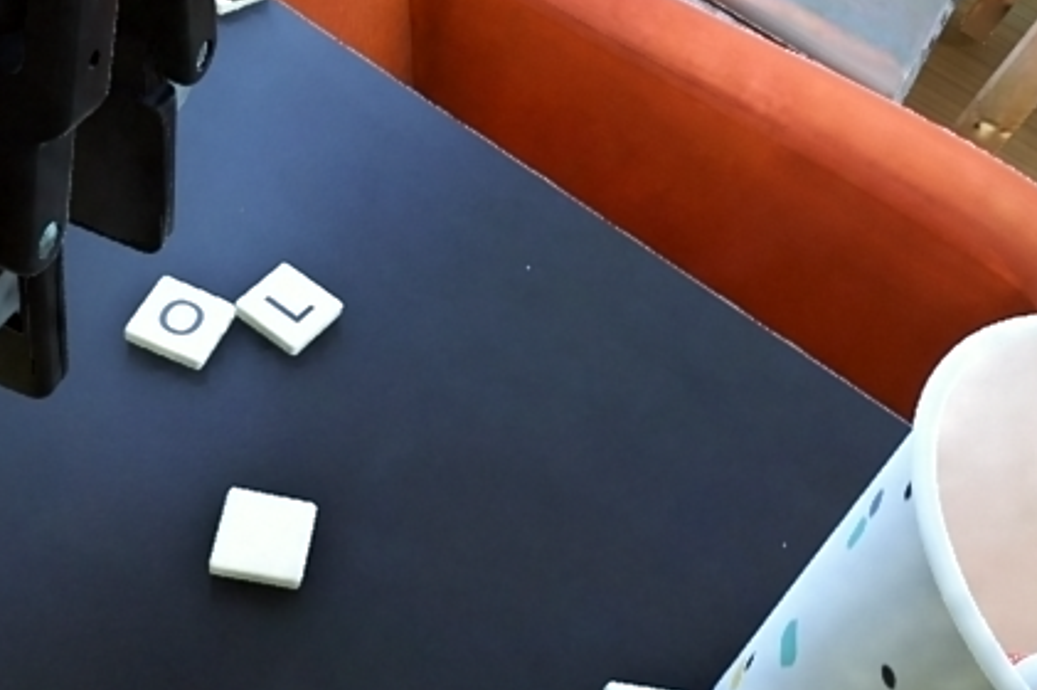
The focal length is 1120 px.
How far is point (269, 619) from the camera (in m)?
0.232
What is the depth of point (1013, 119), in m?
1.402
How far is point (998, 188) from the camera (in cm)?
80.8
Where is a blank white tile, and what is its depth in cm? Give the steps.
Position in the image: (247, 545)
Edge pixels: (219, 530), (307, 547)
Apparent span = √((307 - 219)² + (547 - 530)²) = 90 px
Physical span ≈ 1.9 cm
Distance = focal length · physical span / apparent span = 1120 · 1.9 / 90 = 23.6 cm
